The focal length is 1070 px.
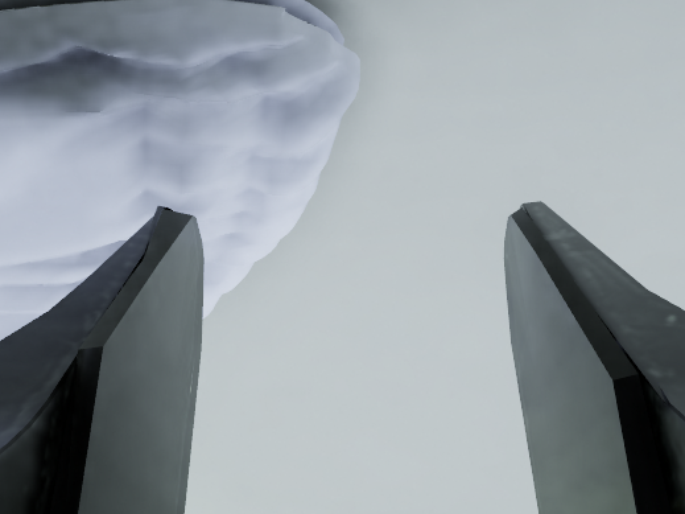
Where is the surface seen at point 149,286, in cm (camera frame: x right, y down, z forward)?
(-2.0, 0.3, 11.3)

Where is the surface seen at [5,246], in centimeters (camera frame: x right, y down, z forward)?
(-5.4, -0.2, 17.4)

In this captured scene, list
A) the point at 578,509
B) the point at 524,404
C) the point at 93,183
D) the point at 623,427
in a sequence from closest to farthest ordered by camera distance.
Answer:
1. the point at 623,427
2. the point at 578,509
3. the point at 524,404
4. the point at 93,183

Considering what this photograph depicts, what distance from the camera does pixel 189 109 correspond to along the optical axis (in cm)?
15.1

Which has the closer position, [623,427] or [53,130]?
[623,427]

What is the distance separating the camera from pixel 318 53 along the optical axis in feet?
0.493

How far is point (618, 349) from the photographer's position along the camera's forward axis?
9.4 centimetres

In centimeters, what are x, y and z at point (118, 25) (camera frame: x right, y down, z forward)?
(-3.0, -3.1, 14.2)

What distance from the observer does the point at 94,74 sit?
0.146 metres

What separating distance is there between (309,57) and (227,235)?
0.141 feet

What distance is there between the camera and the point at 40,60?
14.2 centimetres

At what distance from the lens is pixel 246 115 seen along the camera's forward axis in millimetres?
153

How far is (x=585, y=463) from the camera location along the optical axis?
0.104m

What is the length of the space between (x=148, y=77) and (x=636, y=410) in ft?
0.277

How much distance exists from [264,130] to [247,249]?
0.033m

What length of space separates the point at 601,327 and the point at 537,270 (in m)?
0.022

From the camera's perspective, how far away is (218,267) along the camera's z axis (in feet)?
0.620

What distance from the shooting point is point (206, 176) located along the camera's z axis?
0.533 ft

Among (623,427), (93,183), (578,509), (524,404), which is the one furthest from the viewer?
(93,183)

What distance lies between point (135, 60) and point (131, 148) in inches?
0.85

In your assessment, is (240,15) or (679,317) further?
(240,15)

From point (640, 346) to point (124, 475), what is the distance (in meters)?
0.050

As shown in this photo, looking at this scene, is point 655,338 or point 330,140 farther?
point 330,140
